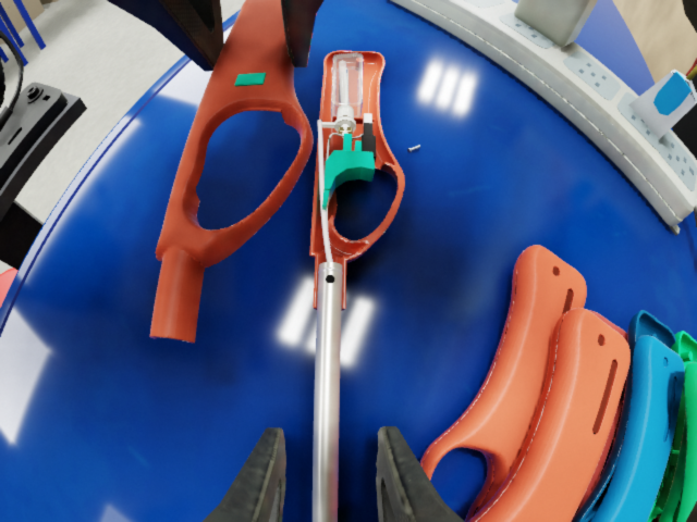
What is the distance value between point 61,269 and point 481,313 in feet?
0.644

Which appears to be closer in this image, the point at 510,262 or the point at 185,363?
the point at 185,363

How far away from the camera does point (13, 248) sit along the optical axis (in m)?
0.172

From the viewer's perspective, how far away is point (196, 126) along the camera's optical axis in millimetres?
87

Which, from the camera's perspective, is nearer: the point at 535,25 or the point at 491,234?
the point at 491,234

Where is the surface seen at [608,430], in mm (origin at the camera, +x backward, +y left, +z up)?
(-85, -89, -58)

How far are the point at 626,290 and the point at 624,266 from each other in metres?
0.014

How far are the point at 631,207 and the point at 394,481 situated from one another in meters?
0.209

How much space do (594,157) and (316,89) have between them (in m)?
0.178

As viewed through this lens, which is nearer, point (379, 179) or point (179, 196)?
point (179, 196)

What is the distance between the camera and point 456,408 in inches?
4.67

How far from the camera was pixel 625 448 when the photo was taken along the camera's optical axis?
8.7 cm

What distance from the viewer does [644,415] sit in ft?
0.286

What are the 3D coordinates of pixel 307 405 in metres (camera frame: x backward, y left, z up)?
(-0.117, 0.015, -0.052)

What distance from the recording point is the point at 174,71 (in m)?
0.185

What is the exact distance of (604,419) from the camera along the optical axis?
0.086 m

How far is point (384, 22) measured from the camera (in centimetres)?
21.0

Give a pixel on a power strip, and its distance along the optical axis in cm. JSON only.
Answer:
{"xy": [579, 76], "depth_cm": 16.6}
